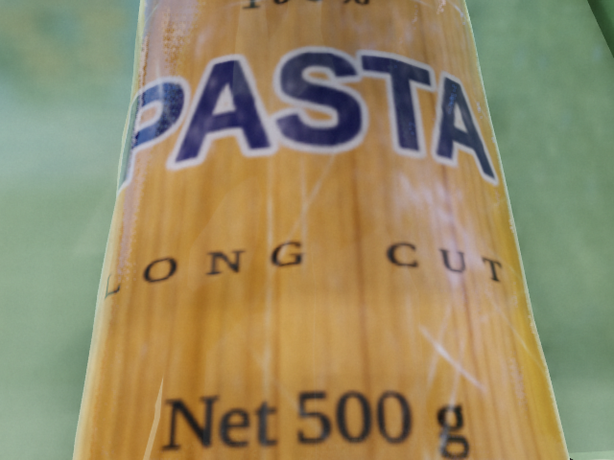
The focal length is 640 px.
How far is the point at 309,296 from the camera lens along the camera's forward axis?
7.7cm

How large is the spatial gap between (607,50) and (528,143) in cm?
4.7

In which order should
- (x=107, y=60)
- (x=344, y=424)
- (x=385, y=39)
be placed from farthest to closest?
(x=107, y=60) > (x=385, y=39) > (x=344, y=424)

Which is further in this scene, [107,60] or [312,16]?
[107,60]

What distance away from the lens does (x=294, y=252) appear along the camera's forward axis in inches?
3.16

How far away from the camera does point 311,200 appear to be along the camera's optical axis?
8.3cm

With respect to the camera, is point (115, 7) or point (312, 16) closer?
point (312, 16)

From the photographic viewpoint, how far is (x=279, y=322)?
77mm

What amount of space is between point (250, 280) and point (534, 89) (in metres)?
0.130

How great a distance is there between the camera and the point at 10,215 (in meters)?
0.159

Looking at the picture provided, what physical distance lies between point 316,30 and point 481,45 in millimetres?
109

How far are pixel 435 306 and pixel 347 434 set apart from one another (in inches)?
0.75

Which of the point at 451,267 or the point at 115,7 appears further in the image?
the point at 115,7

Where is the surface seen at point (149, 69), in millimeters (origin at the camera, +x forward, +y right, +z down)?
(103, -25, -26)

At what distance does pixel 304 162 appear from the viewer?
0.086 metres

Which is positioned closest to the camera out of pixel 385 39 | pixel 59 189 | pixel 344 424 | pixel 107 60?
pixel 344 424

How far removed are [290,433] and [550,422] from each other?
0.034 meters

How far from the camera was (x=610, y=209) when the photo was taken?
6.19 inches

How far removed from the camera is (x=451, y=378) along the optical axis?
0.075 metres

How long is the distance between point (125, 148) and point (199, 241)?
2.6cm

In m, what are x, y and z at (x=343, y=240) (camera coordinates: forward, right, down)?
(0.081, 0.005, 0.001)

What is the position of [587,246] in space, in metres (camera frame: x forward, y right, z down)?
(0.152, 0.066, 0.004)

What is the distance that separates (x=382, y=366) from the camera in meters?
0.074
